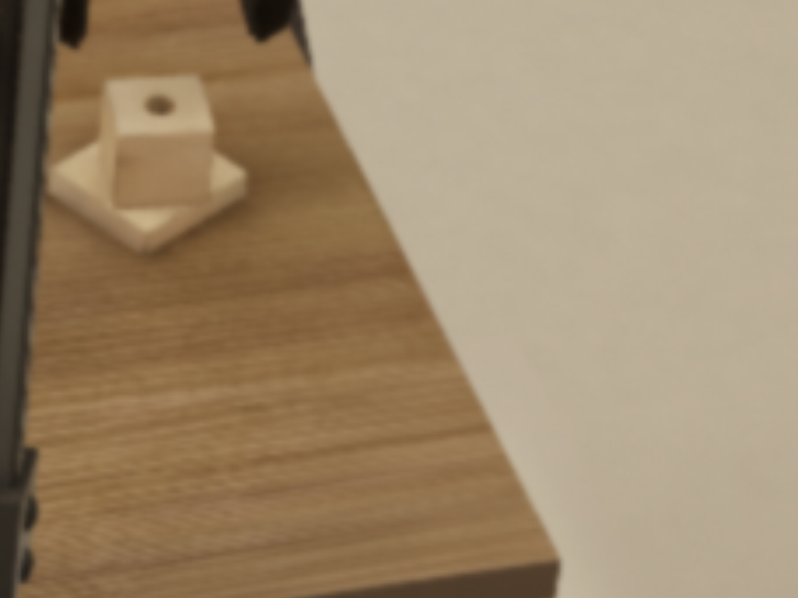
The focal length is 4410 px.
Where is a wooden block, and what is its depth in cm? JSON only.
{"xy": [166, 134], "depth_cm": 135.6}
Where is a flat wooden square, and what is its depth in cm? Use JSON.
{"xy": [85, 197], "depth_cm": 137.6}
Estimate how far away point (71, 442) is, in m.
1.29
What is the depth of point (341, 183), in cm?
140.7
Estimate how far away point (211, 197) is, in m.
1.38
